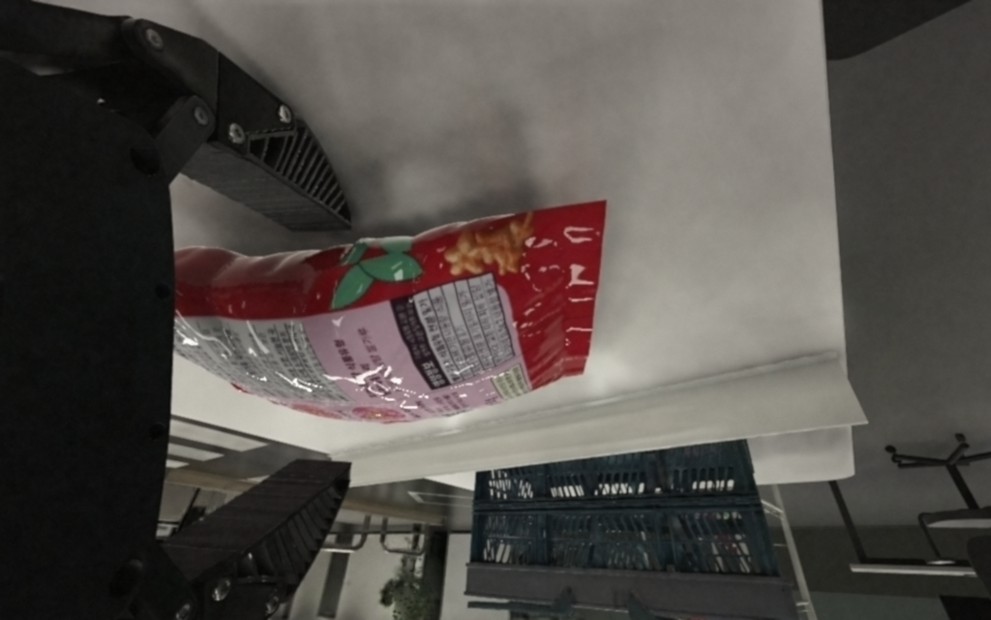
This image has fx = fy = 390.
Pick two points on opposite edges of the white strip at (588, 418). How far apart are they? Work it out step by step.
True span ≈ 48.2 cm
Edges: (372, 445), (851, 387)
Span in the image = √((851 - 372)² + (445 - 387)²) = 482 px
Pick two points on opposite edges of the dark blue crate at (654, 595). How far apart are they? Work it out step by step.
True span ≈ 29.0 cm
Edges: (471, 528), (769, 528)
Span in the image = 769 - 471 = 298 px
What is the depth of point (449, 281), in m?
0.135
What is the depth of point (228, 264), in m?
0.160
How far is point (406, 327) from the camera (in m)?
0.145
